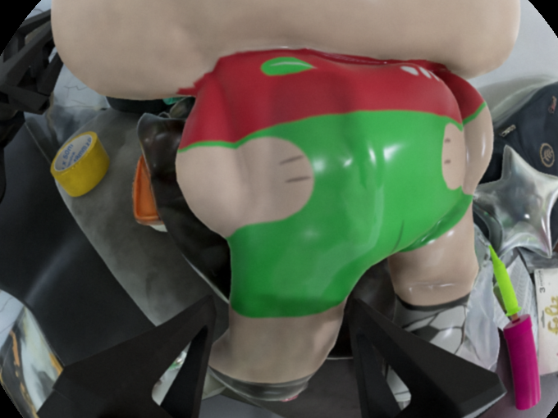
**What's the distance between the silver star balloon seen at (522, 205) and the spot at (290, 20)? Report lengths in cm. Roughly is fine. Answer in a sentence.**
Measured in 3D, the distance from the silver star balloon seen at (522, 205) to the spot at (290, 20) is 39 cm.

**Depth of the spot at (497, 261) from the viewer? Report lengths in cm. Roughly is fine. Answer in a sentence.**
The distance between the camera and the spot at (497, 261) comes out to 22 cm.

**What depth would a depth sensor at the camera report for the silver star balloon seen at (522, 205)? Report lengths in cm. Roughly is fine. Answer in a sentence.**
The silver star balloon seen at (522, 205) has a depth from the camera of 20 cm.

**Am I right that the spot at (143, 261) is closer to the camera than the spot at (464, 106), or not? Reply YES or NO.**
NO.

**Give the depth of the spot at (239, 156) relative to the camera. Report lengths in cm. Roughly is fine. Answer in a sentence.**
Measured from the camera, the spot at (239, 156) is 8 cm away.

